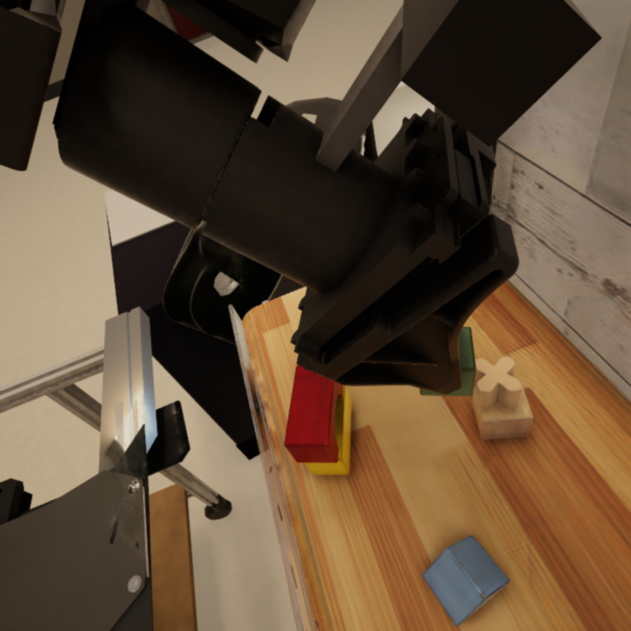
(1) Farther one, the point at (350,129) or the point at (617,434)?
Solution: the point at (617,434)
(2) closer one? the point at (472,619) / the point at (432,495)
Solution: the point at (472,619)
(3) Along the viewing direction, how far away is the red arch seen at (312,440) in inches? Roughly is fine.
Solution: 10 inches
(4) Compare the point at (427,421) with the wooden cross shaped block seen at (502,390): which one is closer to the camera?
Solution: the wooden cross shaped block seen at (502,390)
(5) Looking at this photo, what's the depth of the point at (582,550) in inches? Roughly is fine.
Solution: 9 inches
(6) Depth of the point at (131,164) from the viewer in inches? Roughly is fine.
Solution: 5 inches
